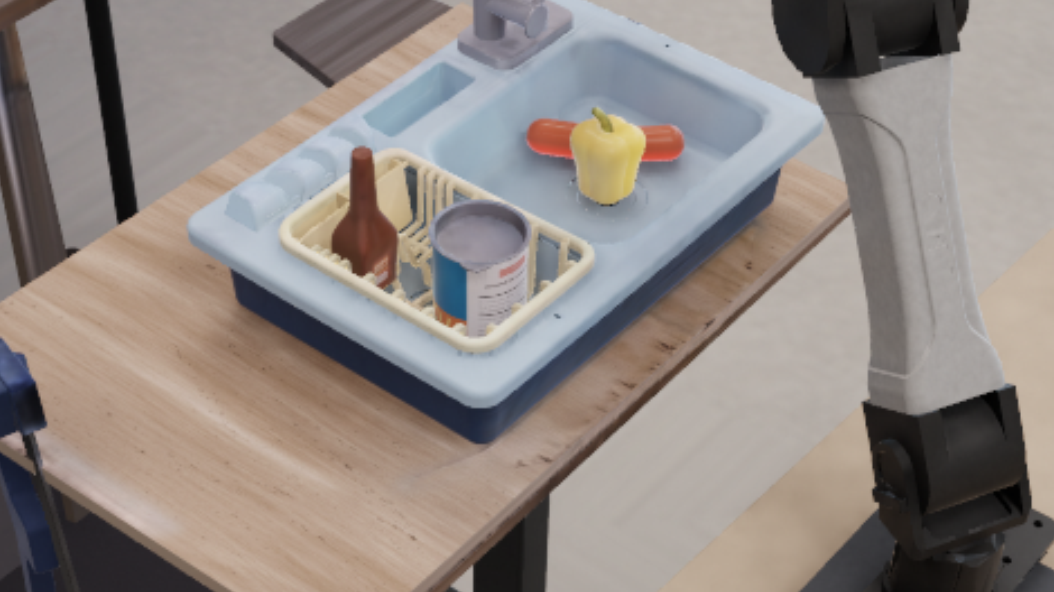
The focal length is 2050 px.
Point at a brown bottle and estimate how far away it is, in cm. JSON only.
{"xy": [364, 241], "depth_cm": 133.3}
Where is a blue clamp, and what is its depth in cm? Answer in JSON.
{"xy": [7, 393], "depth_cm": 127.2}
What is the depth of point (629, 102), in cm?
156.0
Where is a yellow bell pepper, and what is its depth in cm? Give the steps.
Position in the image: (595, 155)
Edges: (591, 199), (614, 116)
Apparent span = sqrt((614 - 591)**2 + (199 - 116)**2) = 86 px
True span ~ 6.2 cm
Distance from the camera = focal length * true span / apparent span = 2050 * 6.2 / 86 = 147.8 cm
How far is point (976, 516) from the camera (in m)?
1.211
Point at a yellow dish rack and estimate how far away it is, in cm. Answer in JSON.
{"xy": [310, 223], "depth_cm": 137.8}
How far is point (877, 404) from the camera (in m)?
1.191
